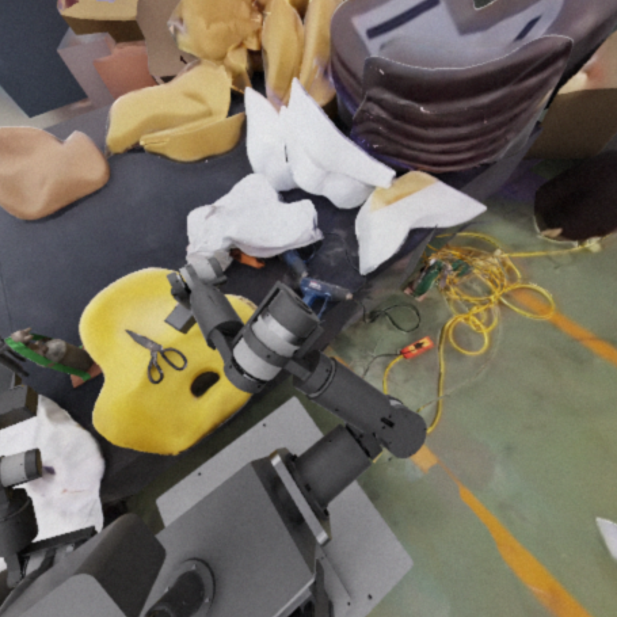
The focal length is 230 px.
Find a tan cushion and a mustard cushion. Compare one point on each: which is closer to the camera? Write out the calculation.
Tan cushion: at (26, 157), depth ≈ 127.5 cm
Mustard cushion: at (195, 91), depth ≈ 159.3 cm
Comparison: 127.5 < 159.3
Closer: tan cushion
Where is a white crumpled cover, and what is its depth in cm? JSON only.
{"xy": [242, 220], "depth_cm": 103.9}
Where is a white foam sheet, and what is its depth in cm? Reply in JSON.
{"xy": [406, 197], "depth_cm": 104.9}
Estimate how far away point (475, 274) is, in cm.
139.0
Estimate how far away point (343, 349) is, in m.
1.239
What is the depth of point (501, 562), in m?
0.867
